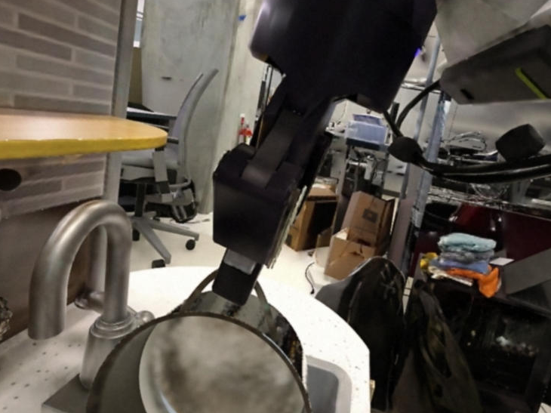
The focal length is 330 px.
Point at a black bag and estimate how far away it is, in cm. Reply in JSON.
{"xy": [445, 404], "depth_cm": 91.9}
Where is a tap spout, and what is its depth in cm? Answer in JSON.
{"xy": [60, 256], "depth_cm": 20.4}
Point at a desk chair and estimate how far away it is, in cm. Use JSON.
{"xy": [162, 165], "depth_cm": 156.6}
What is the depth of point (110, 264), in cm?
28.0
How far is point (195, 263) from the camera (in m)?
1.779
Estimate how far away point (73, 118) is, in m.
0.287
